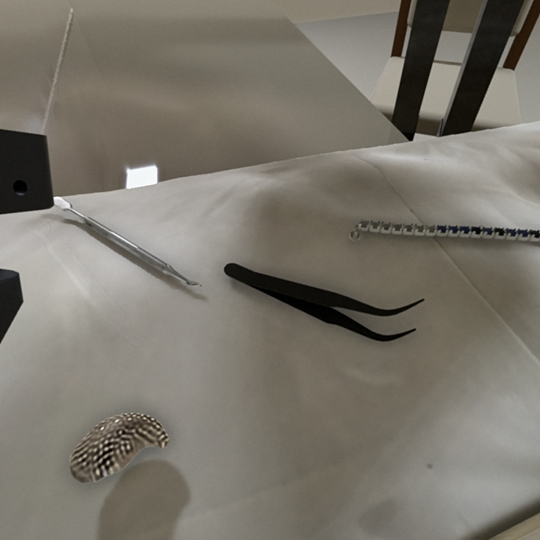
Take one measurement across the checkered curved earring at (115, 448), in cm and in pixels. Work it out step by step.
Actual size: about 1.7 cm
Endpoints: (101, 421), (125, 466)
Size in the image = sqrt((125 - 101)^2 + (466 - 421)^2) = 51 px
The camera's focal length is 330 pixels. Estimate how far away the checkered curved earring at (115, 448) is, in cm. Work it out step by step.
Distance from the camera = focal length * actual size / size in the image = 330 * 1.7 / 51 = 11.0 cm
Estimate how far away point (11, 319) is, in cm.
7.3
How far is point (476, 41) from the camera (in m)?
0.498
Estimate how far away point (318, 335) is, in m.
0.155
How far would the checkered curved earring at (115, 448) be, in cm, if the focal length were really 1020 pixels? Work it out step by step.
Distance from the camera = focal length * actual size / size in the image = 1020 * 1.7 / 51 = 34.0 cm
